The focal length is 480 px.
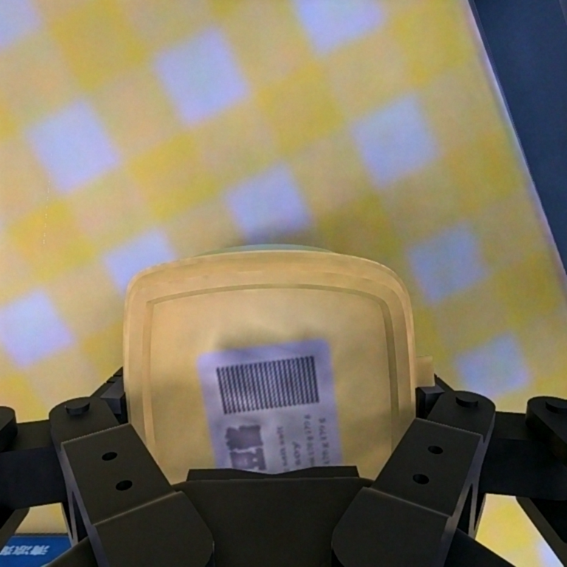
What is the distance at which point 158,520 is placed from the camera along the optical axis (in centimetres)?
6.2

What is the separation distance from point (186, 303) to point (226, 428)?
0.03 m

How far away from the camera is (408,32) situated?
17.3 centimetres

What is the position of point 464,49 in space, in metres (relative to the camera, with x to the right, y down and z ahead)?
(0.066, -0.086, 0.175)

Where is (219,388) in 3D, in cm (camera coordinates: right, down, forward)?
(-1.5, 2.5, 11.2)

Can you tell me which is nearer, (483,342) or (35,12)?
(35,12)

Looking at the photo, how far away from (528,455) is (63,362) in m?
0.17

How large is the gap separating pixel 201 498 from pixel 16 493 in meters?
0.05

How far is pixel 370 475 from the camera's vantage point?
118 mm

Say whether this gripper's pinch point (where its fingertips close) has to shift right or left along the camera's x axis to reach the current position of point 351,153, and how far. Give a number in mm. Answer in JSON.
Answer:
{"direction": "right", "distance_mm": 30}

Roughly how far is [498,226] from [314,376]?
0.395 ft

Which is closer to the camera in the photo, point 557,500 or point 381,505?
point 381,505

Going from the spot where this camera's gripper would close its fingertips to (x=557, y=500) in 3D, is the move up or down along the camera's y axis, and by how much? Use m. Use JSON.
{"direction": "down", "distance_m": 0.019}

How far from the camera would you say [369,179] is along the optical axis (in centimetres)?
18.5

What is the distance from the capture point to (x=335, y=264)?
105 millimetres

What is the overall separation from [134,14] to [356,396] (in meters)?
0.15

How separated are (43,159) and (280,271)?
126 millimetres

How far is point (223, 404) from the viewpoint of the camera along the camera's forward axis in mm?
113

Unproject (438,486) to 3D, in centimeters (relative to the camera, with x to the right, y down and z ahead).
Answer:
(2.3, 3.1, 7.2)

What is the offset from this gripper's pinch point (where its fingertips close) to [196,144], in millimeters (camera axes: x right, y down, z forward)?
(-29, -81, 26)

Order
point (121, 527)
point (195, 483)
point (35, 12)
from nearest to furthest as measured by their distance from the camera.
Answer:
point (121, 527), point (195, 483), point (35, 12)

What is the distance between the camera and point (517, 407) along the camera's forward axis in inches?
8.29

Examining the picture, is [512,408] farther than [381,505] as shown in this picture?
Yes

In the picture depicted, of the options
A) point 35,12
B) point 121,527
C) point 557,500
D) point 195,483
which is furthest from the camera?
point 35,12

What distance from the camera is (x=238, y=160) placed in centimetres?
18.2

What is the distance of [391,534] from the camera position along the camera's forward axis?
0.06 metres

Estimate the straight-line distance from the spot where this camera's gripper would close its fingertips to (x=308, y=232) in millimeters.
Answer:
61
